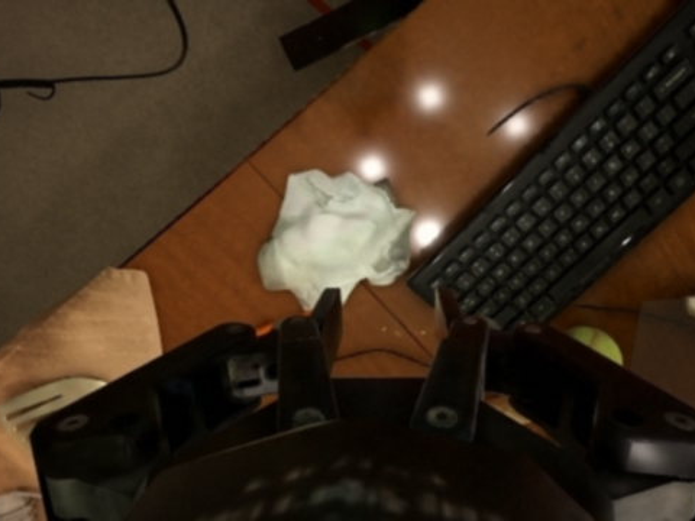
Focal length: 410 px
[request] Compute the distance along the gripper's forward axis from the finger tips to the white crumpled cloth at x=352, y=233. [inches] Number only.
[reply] 8.1
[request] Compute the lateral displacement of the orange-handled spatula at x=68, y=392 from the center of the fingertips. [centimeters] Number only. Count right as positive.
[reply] -32.0
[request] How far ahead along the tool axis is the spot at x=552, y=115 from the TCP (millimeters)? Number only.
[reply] 217
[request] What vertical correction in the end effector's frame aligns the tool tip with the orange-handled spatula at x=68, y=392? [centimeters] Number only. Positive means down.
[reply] 16.1
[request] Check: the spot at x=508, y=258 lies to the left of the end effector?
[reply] Nope
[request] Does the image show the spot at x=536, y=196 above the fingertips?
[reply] Yep
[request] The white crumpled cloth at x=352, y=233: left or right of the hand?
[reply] left
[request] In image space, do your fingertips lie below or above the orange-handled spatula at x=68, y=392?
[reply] Above
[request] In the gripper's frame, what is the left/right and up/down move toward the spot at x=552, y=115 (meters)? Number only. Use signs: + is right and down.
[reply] 0.140, -0.099
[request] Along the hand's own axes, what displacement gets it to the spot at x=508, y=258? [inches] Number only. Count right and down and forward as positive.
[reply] 4.1, 1.1, 7.8
